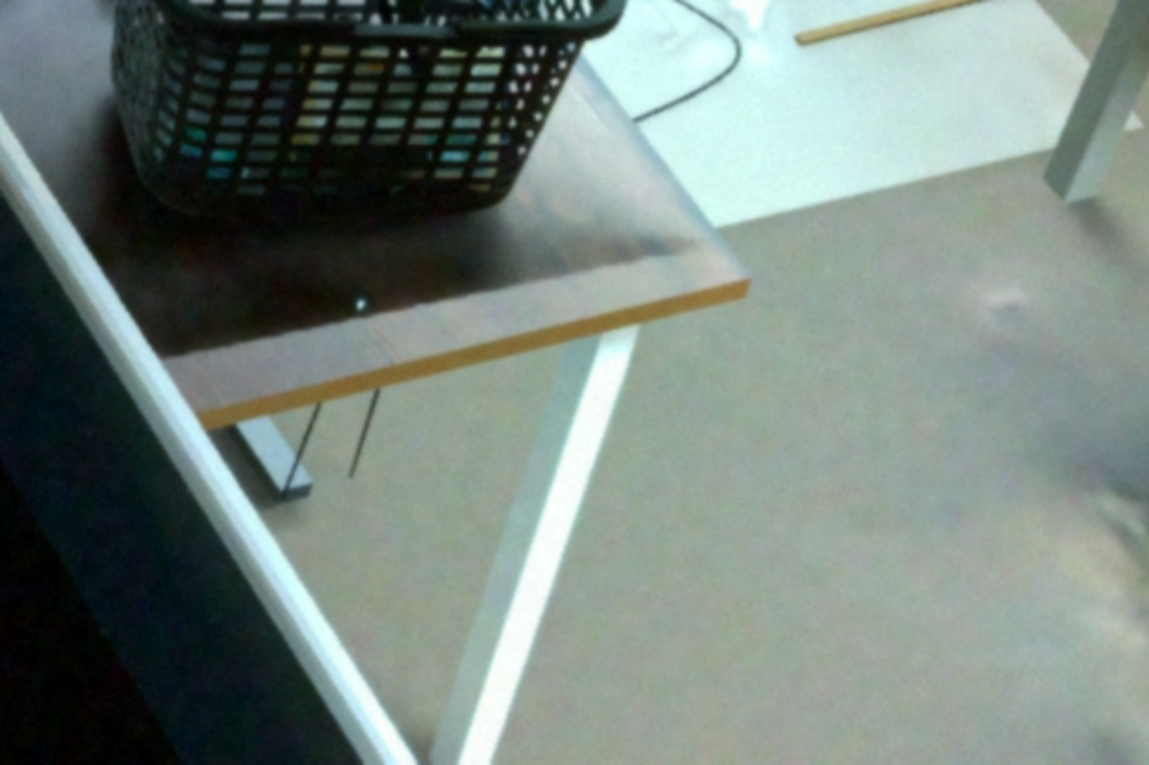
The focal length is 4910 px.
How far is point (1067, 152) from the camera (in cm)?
585.1
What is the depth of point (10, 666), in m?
3.645
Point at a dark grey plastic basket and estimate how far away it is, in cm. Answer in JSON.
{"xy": [245, 95], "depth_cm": 424.5}
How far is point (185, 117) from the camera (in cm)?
426.4
